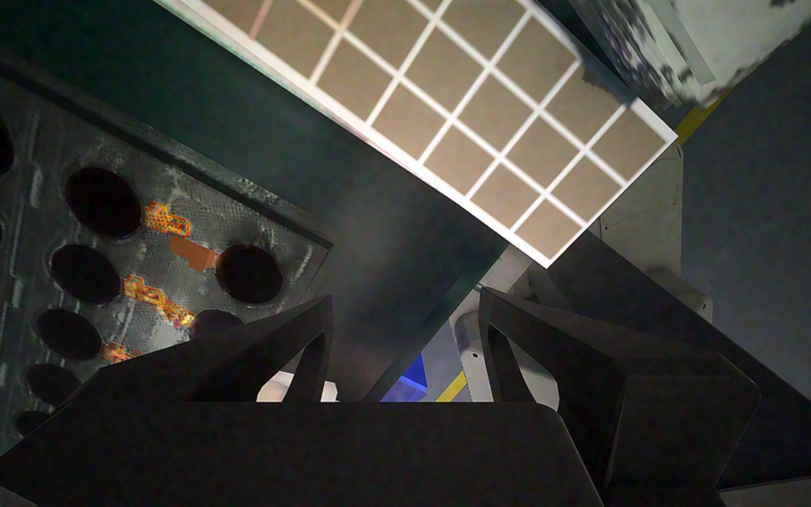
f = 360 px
Operator question: how far should I jog the arm left/right and up/down to center on the dark grey tray at (28, 201) (inches)?
left by 8.5 inches, up by 0.5 inches
Operator question: how far should I jog the arm left/right and up/down to center on the point at (752, 453) (inches)?
right by 10.6 inches, down by 7.3 inches
Operator question: how far should I jog the arm left/right and up/down to center on the point at (531, 196) (inches)?
right by 2.7 inches, up by 0.7 inches
Operator question: how far should I jog the arm left/right and up/down to center on the point at (241, 4) (inches)?
left by 2.9 inches, up by 4.2 inches
